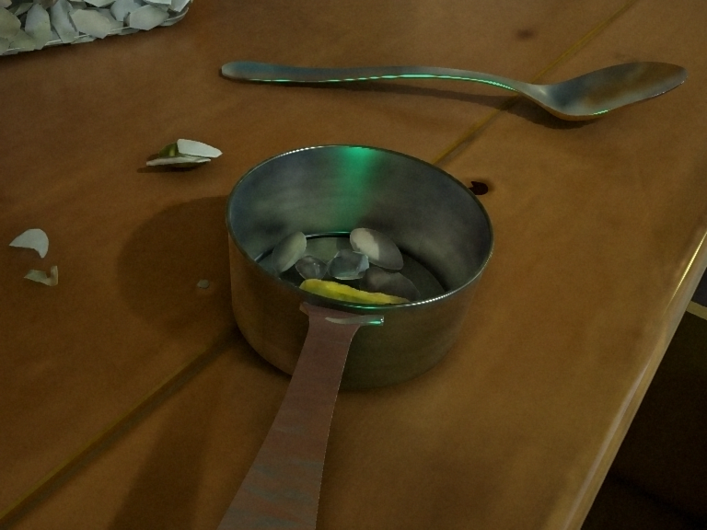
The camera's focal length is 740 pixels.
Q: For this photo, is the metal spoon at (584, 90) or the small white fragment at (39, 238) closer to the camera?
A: the small white fragment
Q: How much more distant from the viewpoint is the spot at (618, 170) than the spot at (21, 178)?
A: 1.6 inches
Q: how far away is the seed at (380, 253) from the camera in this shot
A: 7.7 inches
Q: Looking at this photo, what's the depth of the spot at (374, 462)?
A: 6.0 inches
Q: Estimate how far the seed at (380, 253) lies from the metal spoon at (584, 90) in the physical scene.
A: 5.4 inches
